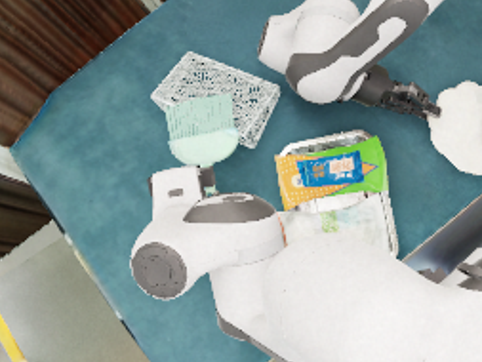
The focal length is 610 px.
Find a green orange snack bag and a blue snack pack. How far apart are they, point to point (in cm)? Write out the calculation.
Green orange snack bag: at (376, 174), depth ≈ 106.8 cm
Blue snack pack: at (324, 172), depth ≈ 105.7 cm
Offset across the image ≈ 9.6 cm
Depth offset = 106.8 - 105.7 = 1.1 cm
Total distance = √(offset across the image² + depth offset²) = √(9.6² + 1.1²) = 9.7 cm
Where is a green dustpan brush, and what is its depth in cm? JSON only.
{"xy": [206, 143], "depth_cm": 102.9}
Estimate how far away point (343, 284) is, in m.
0.422
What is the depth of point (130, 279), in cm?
117.2
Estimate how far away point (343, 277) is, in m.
0.428
